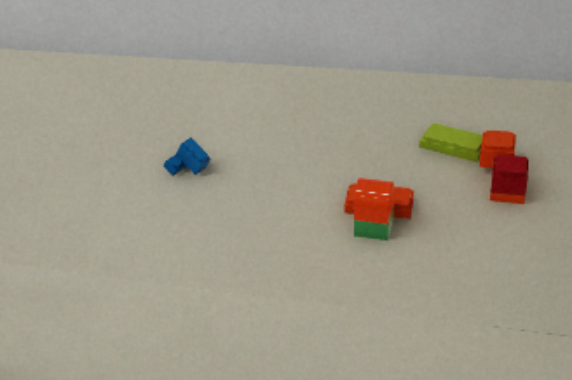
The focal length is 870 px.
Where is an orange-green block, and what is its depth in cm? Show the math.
Pixel: (367, 194)
Edges: (374, 179), (374, 238)
Size in pixels = 238 − 179 = 59 px
Physical size ≈ 5.6 cm
Distance = focal length × physical size ÷ size in pixels = 870 × 5.6 ÷ 59 = 82.6 cm
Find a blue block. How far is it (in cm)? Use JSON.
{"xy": [197, 157], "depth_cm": 89.2}
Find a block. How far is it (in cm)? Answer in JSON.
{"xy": [494, 150], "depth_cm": 84.0}
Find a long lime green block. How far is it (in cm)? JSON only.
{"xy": [443, 135], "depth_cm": 89.6}
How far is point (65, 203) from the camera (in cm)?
89.6
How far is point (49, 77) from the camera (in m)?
1.103
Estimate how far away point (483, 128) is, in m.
0.923
